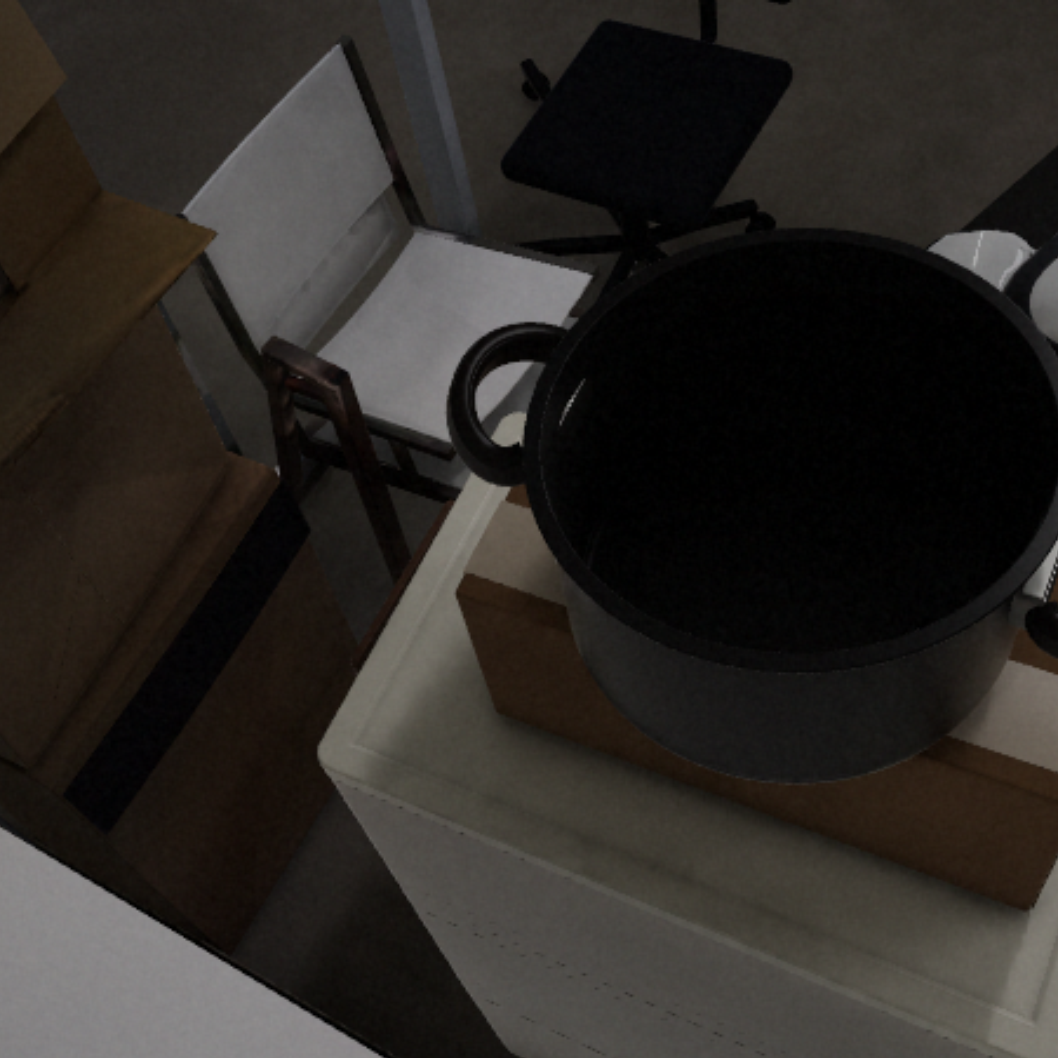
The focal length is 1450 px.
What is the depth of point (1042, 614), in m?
0.609
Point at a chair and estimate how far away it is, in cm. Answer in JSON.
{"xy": [278, 219], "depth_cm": 225.9}
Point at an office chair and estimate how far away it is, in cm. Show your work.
Pixel: (706, 111)
Opposite edges: (536, 187), (789, 83)
Size in the image = sqrt((789 - 536)^2 + (187 - 83)^2) = 274 px
True size: about 51.6 cm
Depth = focal length * true size / size in the image = 1450 * 51.6 / 274 = 273.1 cm
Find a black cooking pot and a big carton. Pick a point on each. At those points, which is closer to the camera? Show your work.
Black cooking pot: pixel (878, 530), depth: about 76.5 cm
Big carton: pixel (217, 788), depth: about 226.9 cm
Depths: 76.5 < 226.9
Closer to the camera: black cooking pot
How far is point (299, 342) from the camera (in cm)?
248.4
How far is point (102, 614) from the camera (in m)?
1.929
